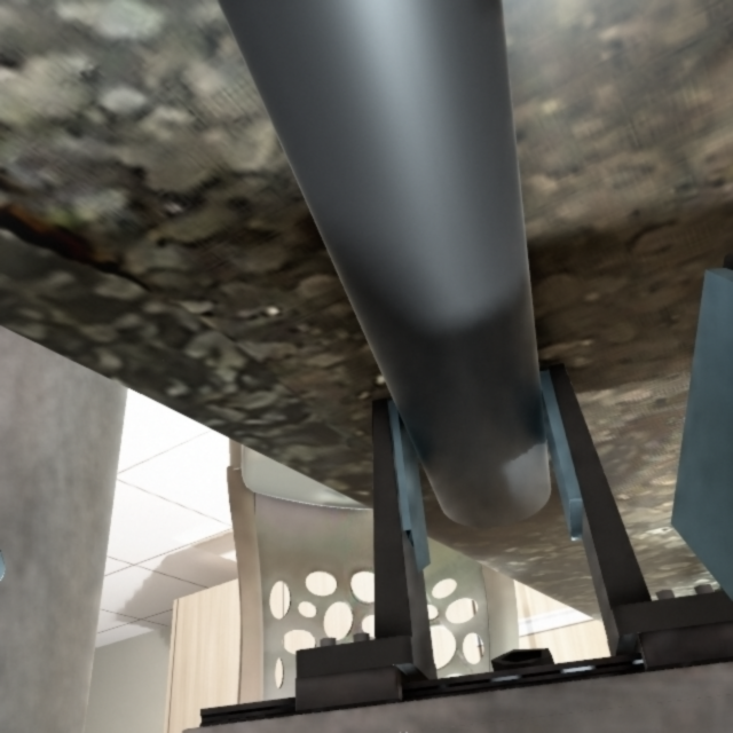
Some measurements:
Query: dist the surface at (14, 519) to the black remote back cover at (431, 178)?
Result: 20.9 centimeters.
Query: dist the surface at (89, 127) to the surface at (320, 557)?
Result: 92.6 centimeters.
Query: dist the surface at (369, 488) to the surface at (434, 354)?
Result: 10.3 centimeters.
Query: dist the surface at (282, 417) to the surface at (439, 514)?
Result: 9.6 centimeters.
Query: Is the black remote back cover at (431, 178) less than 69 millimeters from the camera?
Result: No.
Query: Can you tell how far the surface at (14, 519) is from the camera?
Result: 25.3 centimeters.
